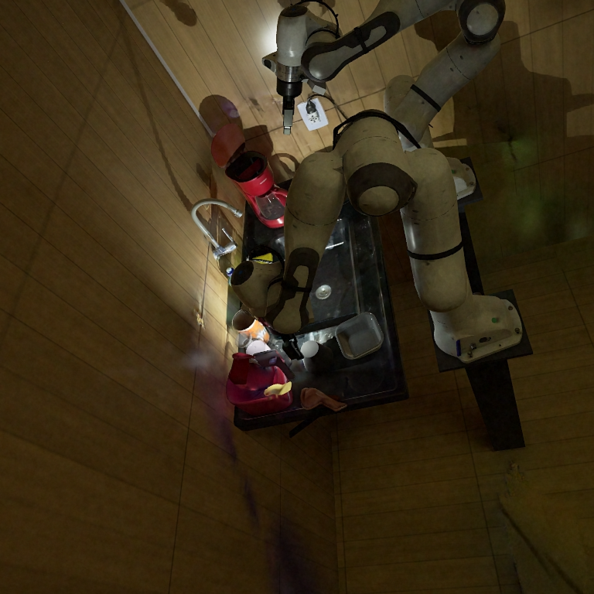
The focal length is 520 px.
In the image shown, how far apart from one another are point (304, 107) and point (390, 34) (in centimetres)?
58.0

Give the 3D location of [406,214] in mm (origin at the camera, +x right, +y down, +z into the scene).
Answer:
(211, -158, 993)

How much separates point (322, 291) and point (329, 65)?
0.789 metres

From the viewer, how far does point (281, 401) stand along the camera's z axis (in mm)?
1460

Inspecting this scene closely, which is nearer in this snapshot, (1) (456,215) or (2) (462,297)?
(1) (456,215)

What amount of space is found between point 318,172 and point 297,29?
0.617 metres

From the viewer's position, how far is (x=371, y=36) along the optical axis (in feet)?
4.111

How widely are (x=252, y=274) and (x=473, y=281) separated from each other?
1181 millimetres

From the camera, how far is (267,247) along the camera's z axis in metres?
1.229

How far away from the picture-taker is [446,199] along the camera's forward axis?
950mm

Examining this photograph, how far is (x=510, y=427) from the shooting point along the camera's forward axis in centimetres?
180.4

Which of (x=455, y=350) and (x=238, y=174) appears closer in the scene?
(x=455, y=350)

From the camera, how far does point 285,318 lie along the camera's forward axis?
1.127 metres

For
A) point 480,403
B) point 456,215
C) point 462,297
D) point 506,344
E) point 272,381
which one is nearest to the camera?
point 456,215

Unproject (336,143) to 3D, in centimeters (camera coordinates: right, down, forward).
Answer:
(7.4, -28.7, 96.5)

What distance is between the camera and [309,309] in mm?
1288

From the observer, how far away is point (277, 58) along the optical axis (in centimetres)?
140.6
